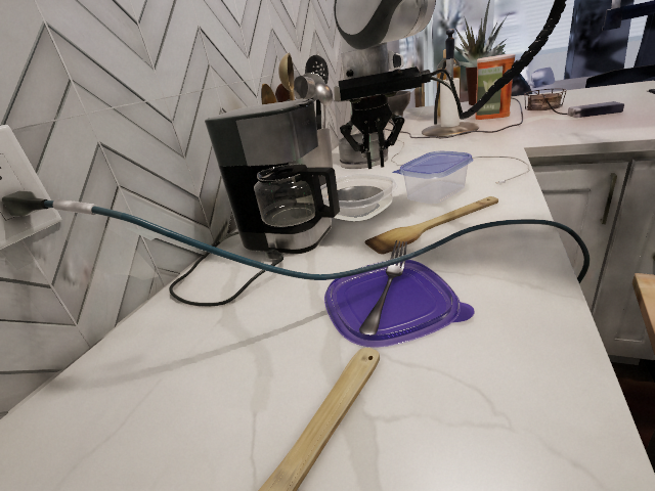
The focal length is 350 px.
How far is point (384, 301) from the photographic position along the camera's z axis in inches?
19.02

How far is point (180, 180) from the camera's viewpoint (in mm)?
645

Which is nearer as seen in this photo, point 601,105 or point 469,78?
point 601,105

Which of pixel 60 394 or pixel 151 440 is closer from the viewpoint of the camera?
pixel 151 440

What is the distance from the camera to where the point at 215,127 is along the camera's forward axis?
0.577 metres

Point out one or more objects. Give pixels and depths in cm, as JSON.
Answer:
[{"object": "clear food storage container", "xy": [356, 209], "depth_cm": 71.1}, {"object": "coffee maker carafe", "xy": [282, 191], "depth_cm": 61.2}, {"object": "purple lid", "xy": [347, 301], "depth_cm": 50.0}, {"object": "wooden spatula", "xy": [353, 377], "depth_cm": 37.2}]

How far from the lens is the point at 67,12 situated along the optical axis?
1.497 feet

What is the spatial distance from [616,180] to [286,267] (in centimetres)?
98.2

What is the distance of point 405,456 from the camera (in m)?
0.301

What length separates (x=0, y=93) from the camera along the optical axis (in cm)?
39.6

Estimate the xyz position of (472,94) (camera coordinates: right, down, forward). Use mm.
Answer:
(694, -723, 1667)

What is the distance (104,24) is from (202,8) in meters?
0.238

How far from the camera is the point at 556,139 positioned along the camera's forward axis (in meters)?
1.017

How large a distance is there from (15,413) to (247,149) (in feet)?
1.509

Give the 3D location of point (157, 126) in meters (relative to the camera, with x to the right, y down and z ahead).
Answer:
(-0.291, -0.203, 0.594)

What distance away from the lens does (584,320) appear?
0.402m

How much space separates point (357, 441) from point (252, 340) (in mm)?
199

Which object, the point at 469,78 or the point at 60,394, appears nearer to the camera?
the point at 60,394
